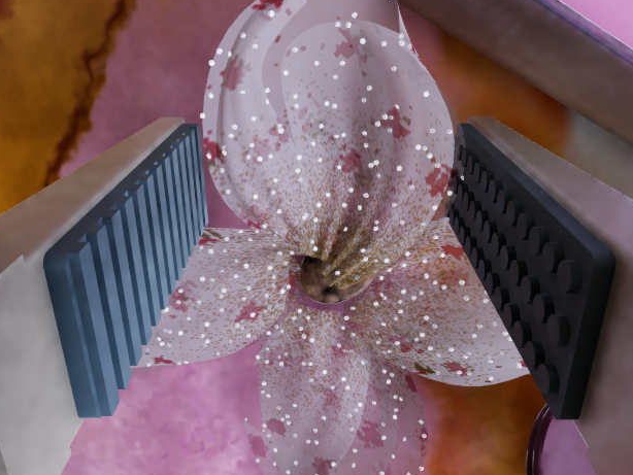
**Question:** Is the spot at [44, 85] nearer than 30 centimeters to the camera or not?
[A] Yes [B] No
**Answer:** A

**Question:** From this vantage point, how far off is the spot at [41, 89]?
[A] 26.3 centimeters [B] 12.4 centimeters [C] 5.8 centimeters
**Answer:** B

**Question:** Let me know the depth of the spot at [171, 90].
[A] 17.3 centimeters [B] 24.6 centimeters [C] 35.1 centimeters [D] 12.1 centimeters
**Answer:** D

